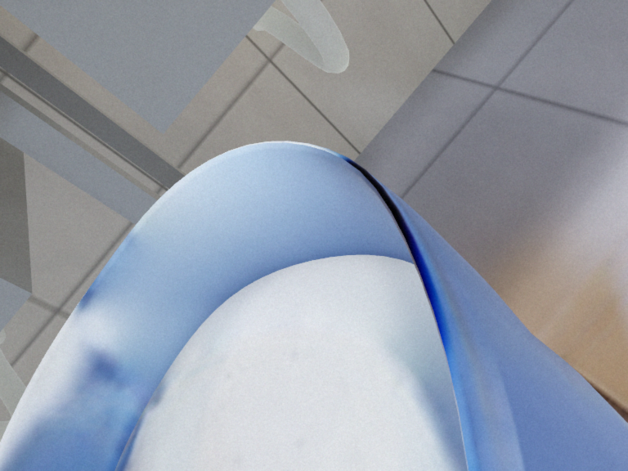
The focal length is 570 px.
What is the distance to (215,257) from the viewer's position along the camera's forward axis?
1.445 ft

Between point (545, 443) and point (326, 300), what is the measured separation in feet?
0.703

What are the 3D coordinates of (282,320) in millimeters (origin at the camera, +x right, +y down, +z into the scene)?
(-24, 64, 426)

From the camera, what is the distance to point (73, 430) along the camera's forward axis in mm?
412

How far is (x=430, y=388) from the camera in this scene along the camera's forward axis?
1.117ft

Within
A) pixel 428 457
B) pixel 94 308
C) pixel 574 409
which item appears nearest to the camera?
pixel 574 409

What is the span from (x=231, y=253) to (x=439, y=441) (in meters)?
0.208

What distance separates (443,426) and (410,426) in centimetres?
2.0

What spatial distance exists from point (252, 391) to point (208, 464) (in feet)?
0.186

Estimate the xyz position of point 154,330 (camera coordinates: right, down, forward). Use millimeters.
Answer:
(-127, 76, 453)

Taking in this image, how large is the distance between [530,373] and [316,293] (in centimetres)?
19.9

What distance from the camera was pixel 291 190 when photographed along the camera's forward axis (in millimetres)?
377

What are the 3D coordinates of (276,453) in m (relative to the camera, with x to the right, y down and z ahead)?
(-0.024, 0.143, 0.372)

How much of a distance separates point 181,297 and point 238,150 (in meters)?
0.152

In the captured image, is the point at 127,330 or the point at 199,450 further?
the point at 127,330

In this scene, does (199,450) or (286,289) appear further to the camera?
(286,289)

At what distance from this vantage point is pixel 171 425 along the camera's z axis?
43.1 centimetres

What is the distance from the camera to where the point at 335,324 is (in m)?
0.398

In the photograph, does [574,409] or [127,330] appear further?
[127,330]

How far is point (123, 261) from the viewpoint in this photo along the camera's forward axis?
0.415 m

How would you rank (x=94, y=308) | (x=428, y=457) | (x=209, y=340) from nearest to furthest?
(x=428, y=457) → (x=94, y=308) → (x=209, y=340)

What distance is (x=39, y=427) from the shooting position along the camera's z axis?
394 millimetres

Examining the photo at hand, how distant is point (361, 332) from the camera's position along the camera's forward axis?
0.384m
